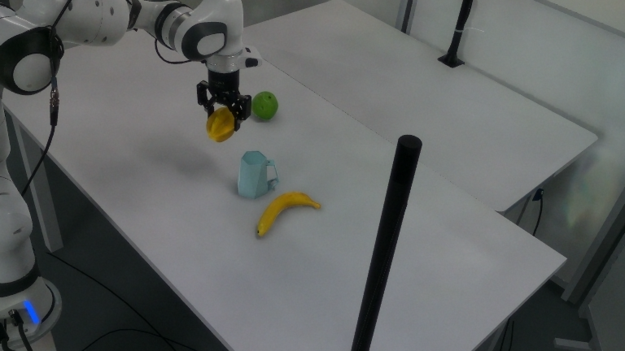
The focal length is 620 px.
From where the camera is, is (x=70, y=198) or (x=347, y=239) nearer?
(x=347, y=239)

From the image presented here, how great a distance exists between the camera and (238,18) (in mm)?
1373

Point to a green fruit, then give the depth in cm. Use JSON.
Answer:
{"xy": [267, 108], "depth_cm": 183.7}

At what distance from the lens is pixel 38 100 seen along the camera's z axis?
1846 millimetres

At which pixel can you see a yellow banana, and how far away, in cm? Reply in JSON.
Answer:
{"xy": [290, 197], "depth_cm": 158.1}

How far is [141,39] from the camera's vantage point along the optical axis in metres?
2.178

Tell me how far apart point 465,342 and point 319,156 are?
0.679 m

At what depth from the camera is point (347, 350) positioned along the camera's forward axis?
1.286m

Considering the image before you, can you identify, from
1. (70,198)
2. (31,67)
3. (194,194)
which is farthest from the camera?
(70,198)

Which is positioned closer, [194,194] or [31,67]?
[31,67]

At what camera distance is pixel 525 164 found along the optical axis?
183.9 centimetres

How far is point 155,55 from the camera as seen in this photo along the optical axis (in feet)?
6.902

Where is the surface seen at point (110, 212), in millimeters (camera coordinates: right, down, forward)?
(-497, 91, 1522)

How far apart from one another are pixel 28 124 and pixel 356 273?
3.368 ft

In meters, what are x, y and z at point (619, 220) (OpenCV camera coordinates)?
(1.049, 0.154, 2.116)

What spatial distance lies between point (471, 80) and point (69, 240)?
165.0 cm

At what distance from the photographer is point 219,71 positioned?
1436mm

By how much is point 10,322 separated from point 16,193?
34.6 centimetres

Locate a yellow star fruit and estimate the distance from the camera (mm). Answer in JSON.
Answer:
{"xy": [225, 119], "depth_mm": 1563}

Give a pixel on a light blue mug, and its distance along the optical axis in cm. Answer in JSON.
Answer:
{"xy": [249, 181], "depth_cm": 157.6}

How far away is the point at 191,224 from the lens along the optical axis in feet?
4.979
